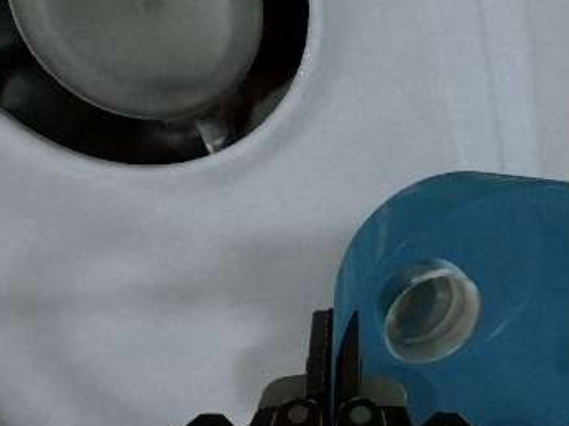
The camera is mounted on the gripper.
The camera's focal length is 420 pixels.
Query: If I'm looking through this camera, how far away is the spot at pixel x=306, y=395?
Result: 11.4 centimeters
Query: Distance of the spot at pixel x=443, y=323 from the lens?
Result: 17.9 centimeters
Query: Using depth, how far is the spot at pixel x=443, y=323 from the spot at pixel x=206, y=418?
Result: 11.4 centimeters
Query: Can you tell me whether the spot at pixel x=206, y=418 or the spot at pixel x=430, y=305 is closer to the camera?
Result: The spot at pixel x=206, y=418
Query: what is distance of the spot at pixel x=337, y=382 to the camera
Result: 11.6 centimeters
